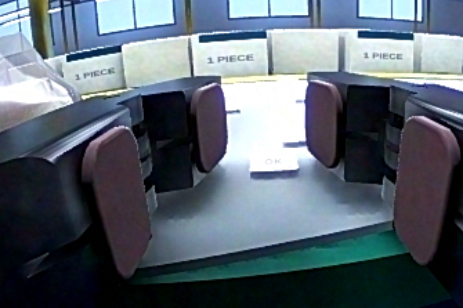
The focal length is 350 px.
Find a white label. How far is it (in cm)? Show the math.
Position in the image: (268, 159)
Edge pixels: (250, 161), (297, 161)
Apparent size = 297 - 250 = 47 px
Actual size: about 2.1 cm
Depth = focal length * actual size / apparent size = 350 * 2.1 / 47 = 15.6 cm
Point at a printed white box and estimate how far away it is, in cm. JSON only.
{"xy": [98, 76], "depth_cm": 44.1}
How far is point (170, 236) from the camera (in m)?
0.10
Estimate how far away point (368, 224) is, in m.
0.11
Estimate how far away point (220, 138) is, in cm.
13.1
